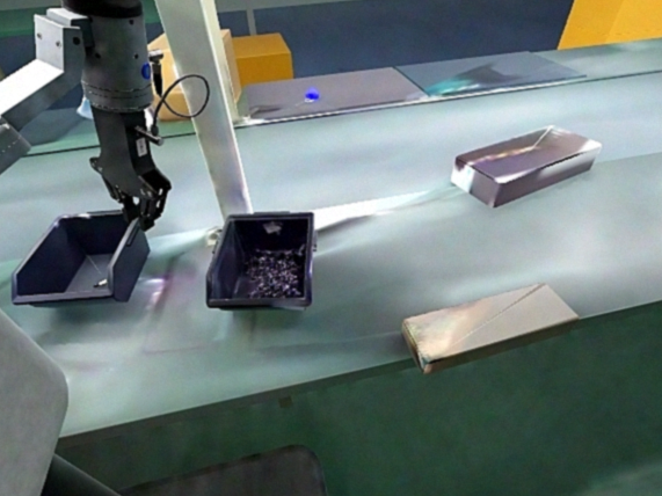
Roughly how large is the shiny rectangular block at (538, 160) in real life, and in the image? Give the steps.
Real size ≈ 27.4 cm
Opposite edges: (459, 187), (596, 141)
Size in pixels = √((596 − 459)² + (187 − 141)²) = 145 px
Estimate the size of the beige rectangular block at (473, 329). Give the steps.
Real size ≈ 20.3 cm
Opposite edges: (409, 348), (566, 303)
Size in pixels = √((566 − 409)² + (348 − 303)²) = 163 px
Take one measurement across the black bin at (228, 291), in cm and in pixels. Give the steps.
Real size ≈ 12.7 cm
Opposite edges: (211, 260), (311, 260)
Size in pixels = 311 − 211 = 100 px
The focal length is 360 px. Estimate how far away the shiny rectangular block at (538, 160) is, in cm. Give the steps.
Depth = focal length × real size ÷ size in pixels = 360 × 27.4 ÷ 145 = 68.0 cm
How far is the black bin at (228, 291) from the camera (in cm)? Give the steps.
Depth = focal length × real size ÷ size in pixels = 360 × 12.7 ÷ 100 = 45.7 cm
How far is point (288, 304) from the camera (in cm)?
42.1
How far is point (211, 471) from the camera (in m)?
0.76
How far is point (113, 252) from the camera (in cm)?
57.5
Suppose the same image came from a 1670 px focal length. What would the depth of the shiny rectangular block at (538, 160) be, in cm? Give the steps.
Depth = focal length × real size ÷ size in pixels = 1670 × 27.4 ÷ 145 = 315.6 cm
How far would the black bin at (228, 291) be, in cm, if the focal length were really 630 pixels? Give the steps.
Depth = focal length × real size ÷ size in pixels = 630 × 12.7 ÷ 100 = 80.0 cm
